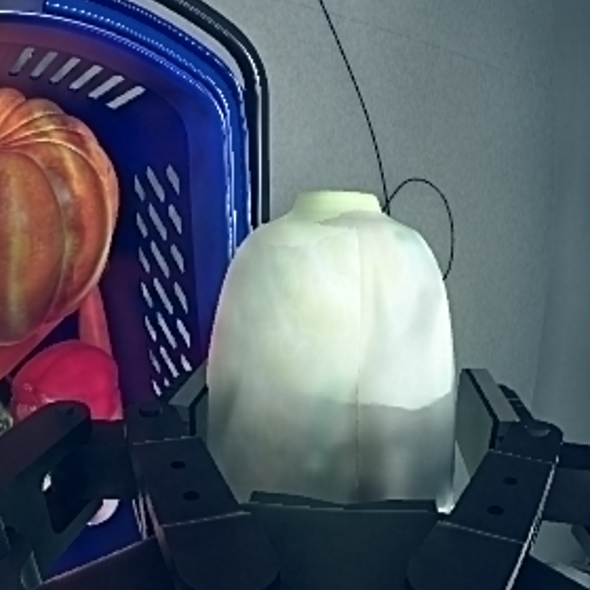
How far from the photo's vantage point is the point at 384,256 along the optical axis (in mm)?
107

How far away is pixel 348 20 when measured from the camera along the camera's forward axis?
0.82 metres

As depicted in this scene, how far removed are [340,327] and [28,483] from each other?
0.216 feet

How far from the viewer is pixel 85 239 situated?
1.007ft

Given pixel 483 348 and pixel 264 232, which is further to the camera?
pixel 483 348

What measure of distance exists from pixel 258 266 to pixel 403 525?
0.06 m

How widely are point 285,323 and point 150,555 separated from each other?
53mm

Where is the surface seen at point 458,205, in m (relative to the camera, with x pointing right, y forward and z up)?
(0.368, 1.136, 0.198)

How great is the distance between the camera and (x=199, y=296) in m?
0.35

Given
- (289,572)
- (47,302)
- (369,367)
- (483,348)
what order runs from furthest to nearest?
(483,348) → (47,302) → (369,367) → (289,572)

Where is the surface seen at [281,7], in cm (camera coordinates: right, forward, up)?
(-2.5, 72.7, 44.0)

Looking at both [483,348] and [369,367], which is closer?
[369,367]

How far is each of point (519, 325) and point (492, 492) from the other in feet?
5.03

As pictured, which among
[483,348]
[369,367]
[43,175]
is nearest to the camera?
[369,367]

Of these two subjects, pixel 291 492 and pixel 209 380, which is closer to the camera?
pixel 291 492

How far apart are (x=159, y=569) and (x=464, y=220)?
1191 mm

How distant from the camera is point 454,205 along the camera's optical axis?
1.12 m

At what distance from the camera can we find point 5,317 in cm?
28.9

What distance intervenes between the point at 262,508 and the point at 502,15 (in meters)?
1.44

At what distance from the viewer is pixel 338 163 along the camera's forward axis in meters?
0.86

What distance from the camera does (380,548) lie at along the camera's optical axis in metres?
0.07

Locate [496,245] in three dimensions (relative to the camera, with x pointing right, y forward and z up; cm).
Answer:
(51.9, 128.9, 12.1)

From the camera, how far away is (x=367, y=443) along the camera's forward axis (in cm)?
10.0
